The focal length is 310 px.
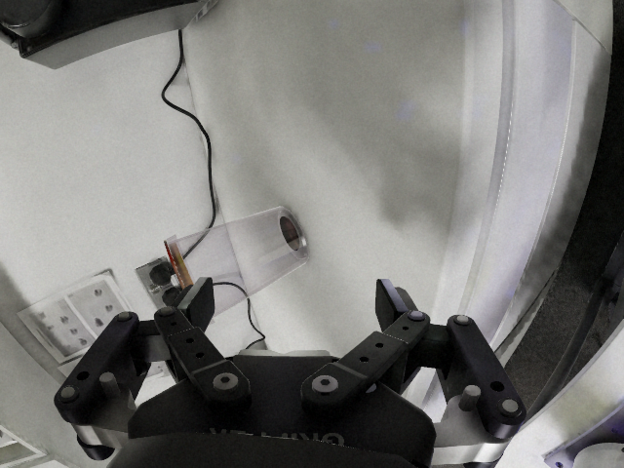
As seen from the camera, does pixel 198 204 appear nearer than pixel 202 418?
No

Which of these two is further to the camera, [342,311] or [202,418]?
[342,311]

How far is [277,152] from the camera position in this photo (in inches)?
11.82

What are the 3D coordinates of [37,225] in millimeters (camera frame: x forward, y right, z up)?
(457, -569, 17)

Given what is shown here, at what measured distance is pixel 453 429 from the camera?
0.07 metres

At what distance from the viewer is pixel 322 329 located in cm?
40.0

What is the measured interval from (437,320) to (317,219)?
0.461ft

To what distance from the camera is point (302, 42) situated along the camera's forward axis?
0.620 feet

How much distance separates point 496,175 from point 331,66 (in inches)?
4.97

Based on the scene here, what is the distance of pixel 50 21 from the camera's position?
178 millimetres

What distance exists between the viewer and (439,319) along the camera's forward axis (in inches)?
7.73

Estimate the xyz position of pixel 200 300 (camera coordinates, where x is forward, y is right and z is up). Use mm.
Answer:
(136, -53, -31)

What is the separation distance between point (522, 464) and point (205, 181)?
0.88 m

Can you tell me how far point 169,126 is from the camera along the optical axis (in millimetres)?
548

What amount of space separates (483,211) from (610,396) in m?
0.32

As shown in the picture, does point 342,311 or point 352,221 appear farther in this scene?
point 342,311

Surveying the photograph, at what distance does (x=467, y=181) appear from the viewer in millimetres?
137
